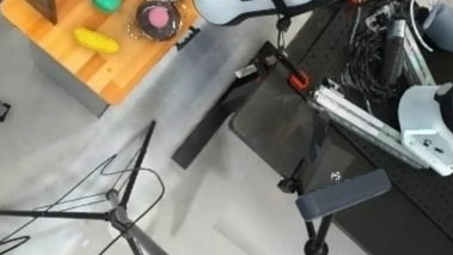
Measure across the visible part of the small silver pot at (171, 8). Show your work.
True size ≈ 10.0 cm
Edges: (136, 16), (181, 23)
Size in pixels = sqrt((181 - 136)^2 + (23 - 16)^2) = 46 px
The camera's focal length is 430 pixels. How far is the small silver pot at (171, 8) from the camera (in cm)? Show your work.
Depth = focal length * true size / size in pixels = 430 * 10.0 / 46 = 93.5 cm
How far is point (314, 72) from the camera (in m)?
0.954
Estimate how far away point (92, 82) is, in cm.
89.2
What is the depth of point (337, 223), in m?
0.943
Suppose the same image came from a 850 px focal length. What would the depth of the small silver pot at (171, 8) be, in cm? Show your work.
Depth = focal length * true size / size in pixels = 850 * 10.0 / 46 = 184.8 cm
